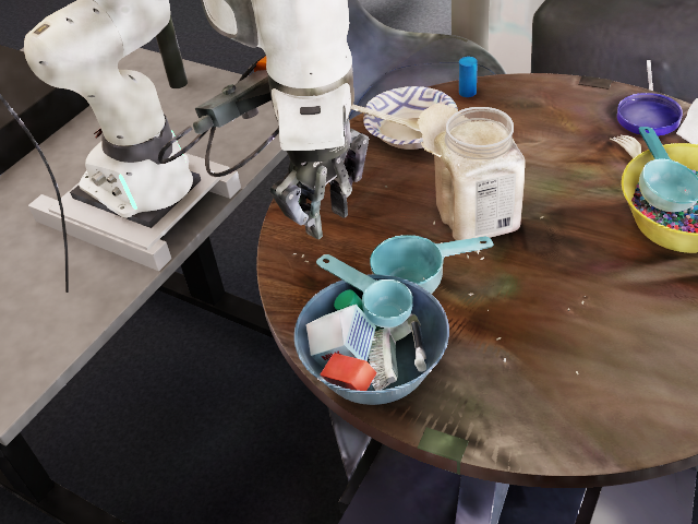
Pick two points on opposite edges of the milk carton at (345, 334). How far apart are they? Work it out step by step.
Physical size ≈ 8.1 cm
Edges: (308, 340), (375, 330)
Size in the image = √((375 - 308)² + (340 - 330)²) = 68 px
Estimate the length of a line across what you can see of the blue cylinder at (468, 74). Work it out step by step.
Physical size ≈ 6.5 cm
Edges: (468, 56), (468, 97)
Size in the image = 97 - 56 = 41 px
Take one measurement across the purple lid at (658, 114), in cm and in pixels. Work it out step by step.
Physical size ≈ 10.0 cm
Edges: (617, 114), (682, 114)
Size in the image = 682 - 617 = 65 px
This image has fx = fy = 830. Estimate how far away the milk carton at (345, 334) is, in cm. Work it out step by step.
Depth = focal length × physical size / size in the image = 830 × 8.1 / 68 = 98.9 cm
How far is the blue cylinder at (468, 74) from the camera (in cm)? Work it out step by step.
Depth = focal length × physical size / size in the image = 830 × 6.5 / 41 = 131.6 cm
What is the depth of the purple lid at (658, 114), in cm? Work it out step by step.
Depth = focal length × physical size / size in the image = 830 × 10.0 / 65 = 127.7 cm
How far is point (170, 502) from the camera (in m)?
2.10
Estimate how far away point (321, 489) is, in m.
2.09
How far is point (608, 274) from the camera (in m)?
1.06
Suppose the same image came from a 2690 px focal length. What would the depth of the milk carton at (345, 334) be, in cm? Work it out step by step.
Depth = focal length × physical size / size in the image = 2690 × 8.1 / 68 = 320.4 cm
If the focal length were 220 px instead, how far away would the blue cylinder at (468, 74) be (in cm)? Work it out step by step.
Depth = focal length × physical size / size in the image = 220 × 6.5 / 41 = 34.9 cm
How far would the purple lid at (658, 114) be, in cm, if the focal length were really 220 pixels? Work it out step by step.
Depth = focal length × physical size / size in the image = 220 × 10.0 / 65 = 33.8 cm
